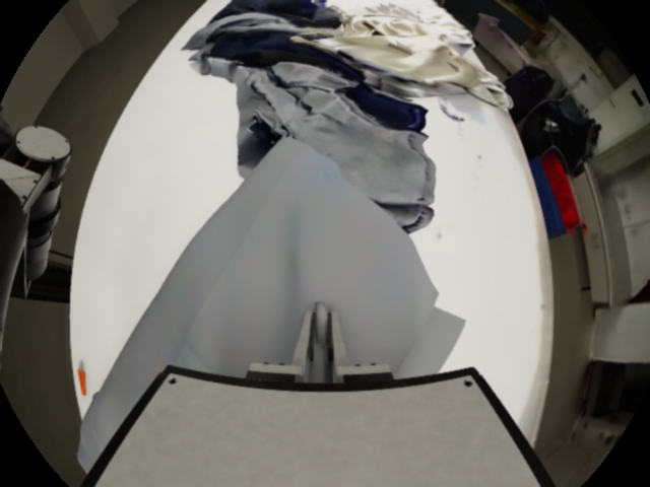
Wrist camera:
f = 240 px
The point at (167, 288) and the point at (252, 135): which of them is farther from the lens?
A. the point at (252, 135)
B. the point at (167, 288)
A
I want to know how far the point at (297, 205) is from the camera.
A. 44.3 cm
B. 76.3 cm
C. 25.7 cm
C
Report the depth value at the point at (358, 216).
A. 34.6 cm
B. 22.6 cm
B
